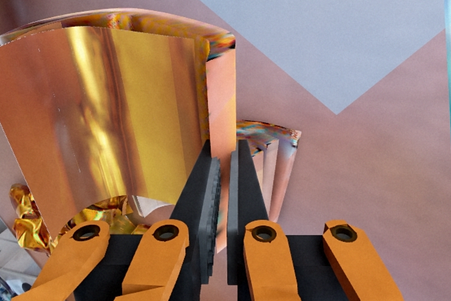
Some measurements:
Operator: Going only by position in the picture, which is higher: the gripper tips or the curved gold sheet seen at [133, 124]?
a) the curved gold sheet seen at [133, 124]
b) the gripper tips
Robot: a)
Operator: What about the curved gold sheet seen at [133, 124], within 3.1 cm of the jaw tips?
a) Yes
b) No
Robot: b)
